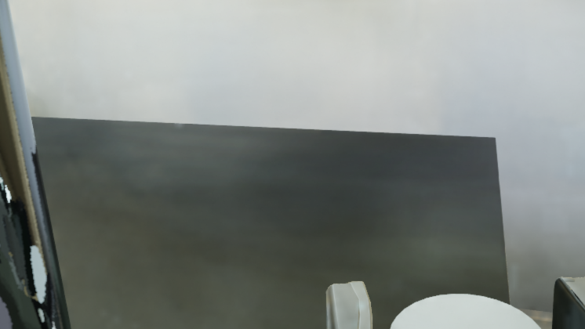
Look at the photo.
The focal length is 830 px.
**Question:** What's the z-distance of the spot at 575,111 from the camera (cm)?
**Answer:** approx. 85.1 centimetres

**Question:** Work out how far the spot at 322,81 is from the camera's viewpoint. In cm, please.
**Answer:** approx. 90.7 centimetres

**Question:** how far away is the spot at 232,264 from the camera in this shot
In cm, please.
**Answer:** approx. 53.7 centimetres

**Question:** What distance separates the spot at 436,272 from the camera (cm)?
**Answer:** approx. 52.0 centimetres

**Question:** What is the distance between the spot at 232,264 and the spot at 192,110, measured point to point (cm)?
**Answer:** approx. 45.3 centimetres

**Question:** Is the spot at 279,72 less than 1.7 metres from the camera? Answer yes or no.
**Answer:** yes

